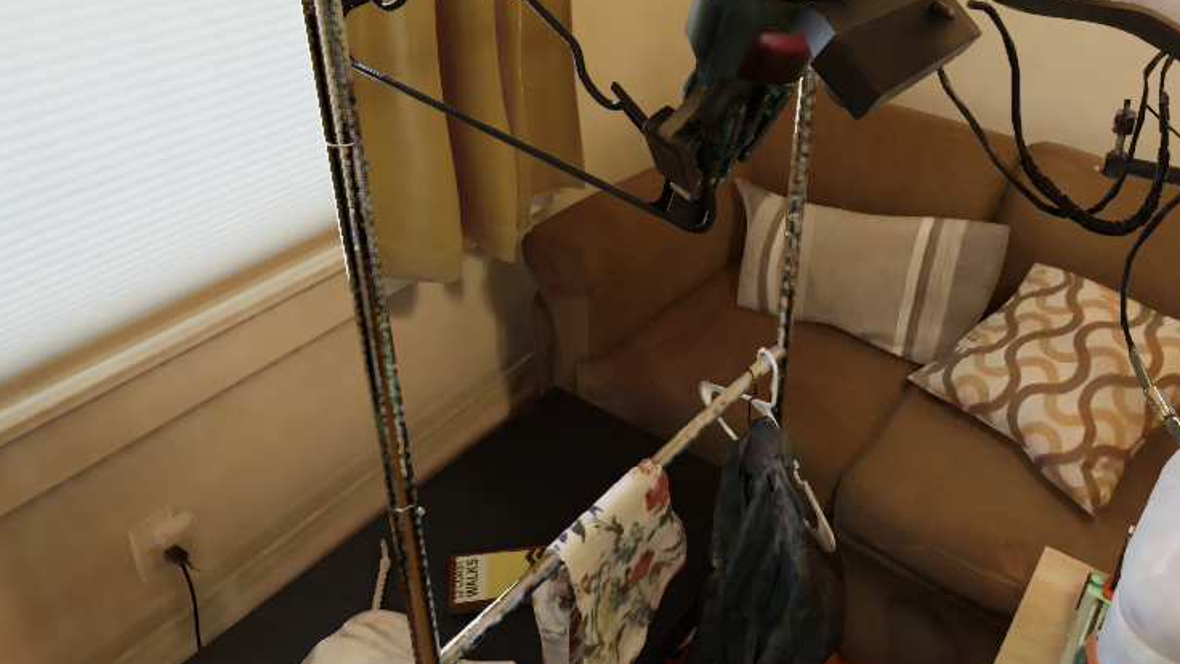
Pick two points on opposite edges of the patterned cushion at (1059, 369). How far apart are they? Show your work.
Actual size ≈ 39.0 cm
Edge pixels: (989, 317), (1149, 437)
Apparent size = √((1149 − 989)² + (437 − 317)²) = 200 px
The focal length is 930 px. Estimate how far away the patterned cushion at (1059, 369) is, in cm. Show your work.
Depth = focal length × actual size ÷ apparent size = 930 × 39.0 ÷ 200 = 181.3 cm
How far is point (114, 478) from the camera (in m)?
1.61
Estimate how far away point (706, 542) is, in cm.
162.6
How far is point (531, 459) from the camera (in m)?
1.79
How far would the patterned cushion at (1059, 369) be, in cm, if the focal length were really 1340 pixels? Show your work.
Depth = focal length × actual size ÷ apparent size = 1340 × 39.0 ÷ 200 = 261.3 cm
